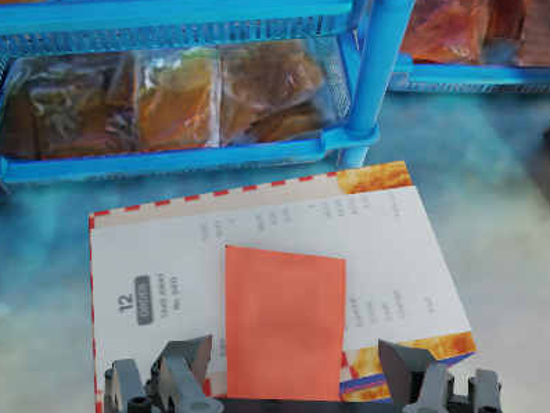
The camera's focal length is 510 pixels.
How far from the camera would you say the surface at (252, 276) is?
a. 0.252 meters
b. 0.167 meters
a. 0.252 meters
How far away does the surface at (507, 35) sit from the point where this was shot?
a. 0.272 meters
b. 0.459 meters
b. 0.459 meters
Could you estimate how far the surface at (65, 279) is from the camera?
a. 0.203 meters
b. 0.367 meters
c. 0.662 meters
b. 0.367 meters
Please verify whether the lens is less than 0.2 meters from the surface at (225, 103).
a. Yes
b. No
b. No
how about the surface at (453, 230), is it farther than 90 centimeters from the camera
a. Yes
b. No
b. No
